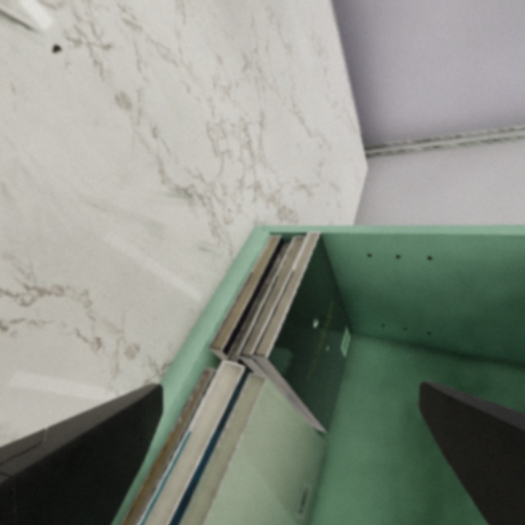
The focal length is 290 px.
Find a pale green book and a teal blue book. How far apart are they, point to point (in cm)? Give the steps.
Pale green book: at (265, 490), depth ≈ 25.0 cm
Teal blue book: at (179, 473), depth ≈ 20.4 cm
Gap across the image ≈ 7.3 cm
Depth gap = 25.0 - 20.4 = 4.6 cm
Total distance = √(gap across the image² + depth gap²) = √(7.3² + 4.6²) = 8.6 cm
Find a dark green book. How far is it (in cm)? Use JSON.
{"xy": [323, 334], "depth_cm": 34.7}
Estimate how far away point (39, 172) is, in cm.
17.9
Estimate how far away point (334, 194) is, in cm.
62.2
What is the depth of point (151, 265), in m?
0.25
